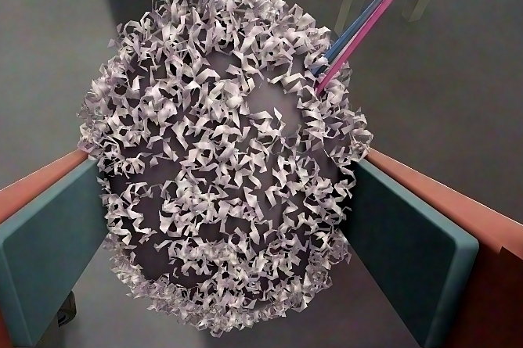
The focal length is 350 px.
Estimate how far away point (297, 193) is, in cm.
8.3
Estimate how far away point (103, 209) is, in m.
0.089
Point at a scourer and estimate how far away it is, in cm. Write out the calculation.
Pixel: (257, 140)
Endpoints: (101, 190), (360, 109)
Span in pixels = sqrt((360 - 101)^2 + (190 - 109)^2) = 271 px
Real span: about 6.5 cm
Distance = focal length * real span / span in pixels = 350 * 6.5 / 271 = 8.4 cm
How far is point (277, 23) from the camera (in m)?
0.075
